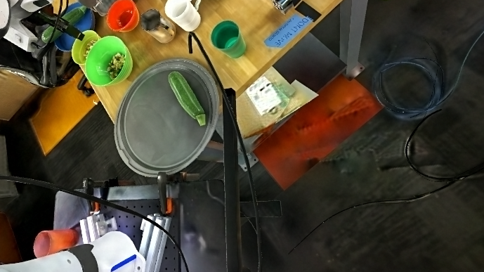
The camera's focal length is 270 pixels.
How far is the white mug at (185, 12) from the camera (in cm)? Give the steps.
Actual size ≈ 9.0 cm
Edge pixels: (165, 12), (197, 12)
Size in the image = 197 - 165 = 32 px
Distance from the camera = focal length · actual size / size in the image = 270 · 9.0 / 32 = 75.9 cm
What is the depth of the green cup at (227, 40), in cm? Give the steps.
Actual size ≈ 9.9 cm
Edge pixels: (219, 23), (236, 58)
Size in the image = √((236 - 219)² + (58 - 23)²) = 39 px
Distance from the camera = focal length · actual size / size in the image = 270 · 9.9 / 39 = 68.5 cm
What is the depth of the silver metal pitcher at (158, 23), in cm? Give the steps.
Actual size ≈ 6.2 cm
Edge pixels: (150, 34), (164, 17)
Size in the image = √((164 - 150)² + (34 - 17)²) = 22 px
Distance from the camera = focal length · actual size / size in the image = 270 · 6.2 / 22 = 76.1 cm
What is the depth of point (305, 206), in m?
1.322
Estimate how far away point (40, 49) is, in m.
1.206
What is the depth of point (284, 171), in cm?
138.6
